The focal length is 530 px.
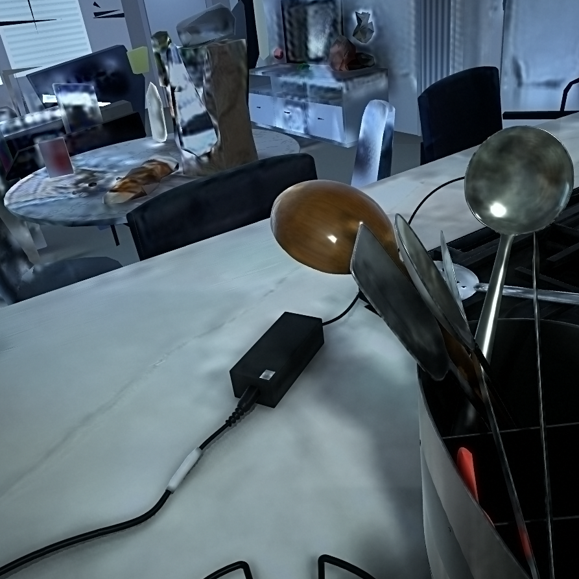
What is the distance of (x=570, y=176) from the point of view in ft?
1.07

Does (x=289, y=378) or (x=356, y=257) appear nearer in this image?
(x=356, y=257)

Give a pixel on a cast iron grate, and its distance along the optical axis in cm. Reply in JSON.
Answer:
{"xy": [566, 254], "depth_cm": 61.5}

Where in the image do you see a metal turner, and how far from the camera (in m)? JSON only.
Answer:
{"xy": [434, 358], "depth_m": 0.275}

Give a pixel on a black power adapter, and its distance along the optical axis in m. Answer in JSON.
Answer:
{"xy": [270, 356], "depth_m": 0.511}

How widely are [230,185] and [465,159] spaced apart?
47.2cm

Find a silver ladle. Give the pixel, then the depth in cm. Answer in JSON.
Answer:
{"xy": [512, 203], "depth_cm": 35.5}

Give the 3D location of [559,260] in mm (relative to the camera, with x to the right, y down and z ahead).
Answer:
(307, -33, 608)

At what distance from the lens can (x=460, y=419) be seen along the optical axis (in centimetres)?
33.6

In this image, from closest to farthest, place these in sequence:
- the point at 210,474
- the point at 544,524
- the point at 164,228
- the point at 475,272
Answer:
1. the point at 544,524
2. the point at 210,474
3. the point at 475,272
4. the point at 164,228

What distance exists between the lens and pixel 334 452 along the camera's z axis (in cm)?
44.2

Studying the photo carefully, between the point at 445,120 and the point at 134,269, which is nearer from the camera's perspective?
the point at 134,269

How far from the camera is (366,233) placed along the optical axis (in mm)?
273

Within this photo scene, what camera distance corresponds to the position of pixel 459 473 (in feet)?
0.71

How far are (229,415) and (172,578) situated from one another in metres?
0.15

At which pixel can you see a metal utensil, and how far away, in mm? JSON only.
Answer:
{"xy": [417, 254], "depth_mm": 288}

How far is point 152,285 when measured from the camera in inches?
29.21

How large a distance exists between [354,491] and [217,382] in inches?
7.46

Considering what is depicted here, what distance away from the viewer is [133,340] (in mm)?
625

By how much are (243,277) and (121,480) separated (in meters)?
0.34

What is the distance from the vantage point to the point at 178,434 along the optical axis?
482mm

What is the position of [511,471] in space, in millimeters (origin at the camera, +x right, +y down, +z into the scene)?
(124, 101, 301)
